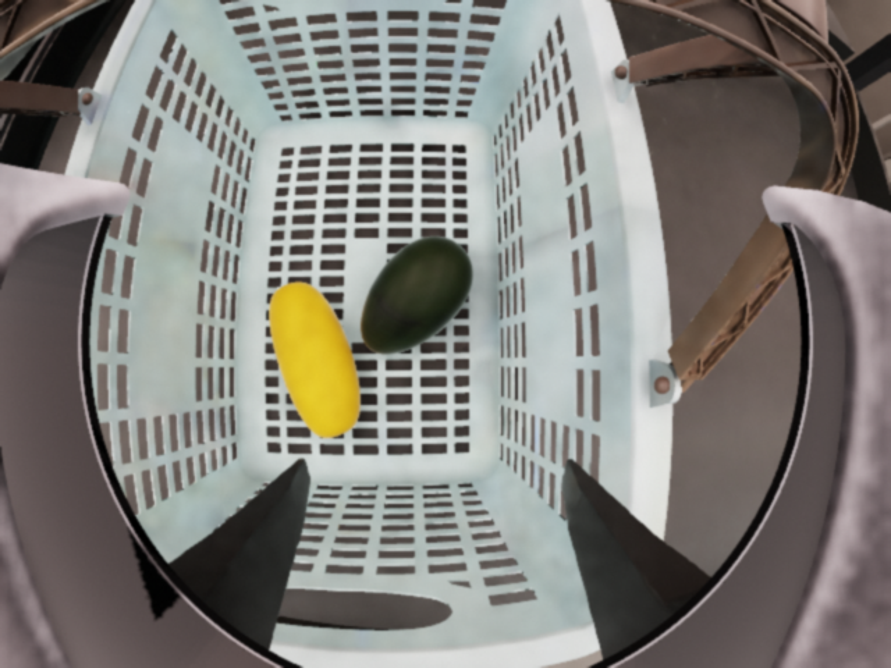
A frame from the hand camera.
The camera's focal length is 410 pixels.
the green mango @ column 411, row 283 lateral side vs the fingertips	Left
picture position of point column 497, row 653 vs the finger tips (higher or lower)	Lower
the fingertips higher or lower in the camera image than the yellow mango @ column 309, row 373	Lower
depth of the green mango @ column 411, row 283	270 mm
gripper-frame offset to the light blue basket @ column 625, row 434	Right: 78 mm, down: 17 mm and forward: 35 mm
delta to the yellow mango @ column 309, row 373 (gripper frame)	Left: 91 mm, down: 57 mm and forward: 144 mm
